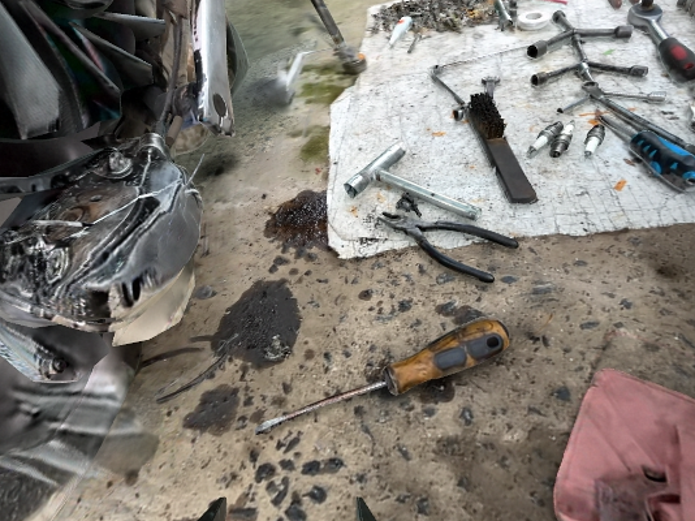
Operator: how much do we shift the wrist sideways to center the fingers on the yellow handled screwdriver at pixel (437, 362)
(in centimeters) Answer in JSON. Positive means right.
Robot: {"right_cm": 10.8}
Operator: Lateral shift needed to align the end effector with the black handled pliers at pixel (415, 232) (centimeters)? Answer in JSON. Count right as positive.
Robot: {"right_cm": 11.6}
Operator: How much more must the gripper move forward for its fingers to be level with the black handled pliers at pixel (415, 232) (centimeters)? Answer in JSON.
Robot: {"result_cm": 36.9}
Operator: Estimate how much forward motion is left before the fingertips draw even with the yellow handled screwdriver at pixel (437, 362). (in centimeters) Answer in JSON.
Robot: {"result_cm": 22.3}
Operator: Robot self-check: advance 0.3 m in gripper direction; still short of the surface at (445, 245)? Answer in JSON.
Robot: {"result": true}
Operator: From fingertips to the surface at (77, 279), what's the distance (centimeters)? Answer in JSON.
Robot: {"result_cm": 12.2}
